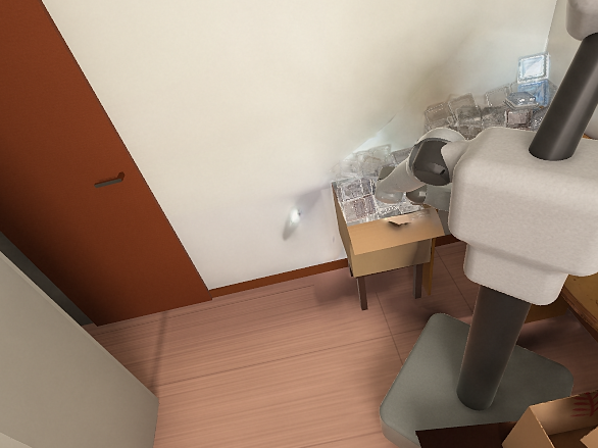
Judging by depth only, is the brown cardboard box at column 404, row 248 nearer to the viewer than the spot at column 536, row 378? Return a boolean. False
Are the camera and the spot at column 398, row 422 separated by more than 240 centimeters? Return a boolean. False
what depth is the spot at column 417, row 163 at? About 86.9 centimeters.
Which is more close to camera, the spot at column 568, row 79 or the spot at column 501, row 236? The spot at column 568, row 79.
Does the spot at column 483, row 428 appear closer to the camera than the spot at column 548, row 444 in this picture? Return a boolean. False
